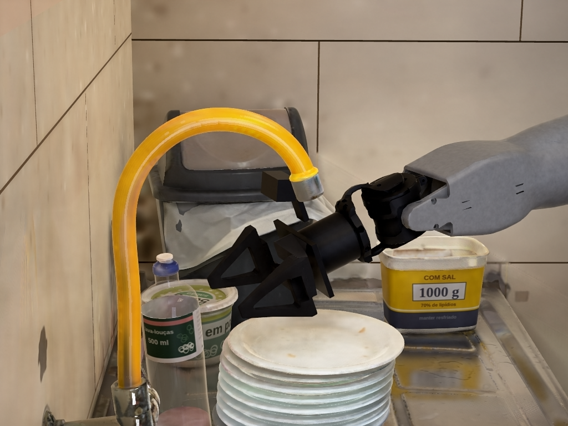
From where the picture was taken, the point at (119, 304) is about 1.00 meters away.
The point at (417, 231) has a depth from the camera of 1.32 meters.
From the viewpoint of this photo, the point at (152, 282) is 1.88 meters away.
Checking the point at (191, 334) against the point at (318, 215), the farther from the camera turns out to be the point at (318, 215).
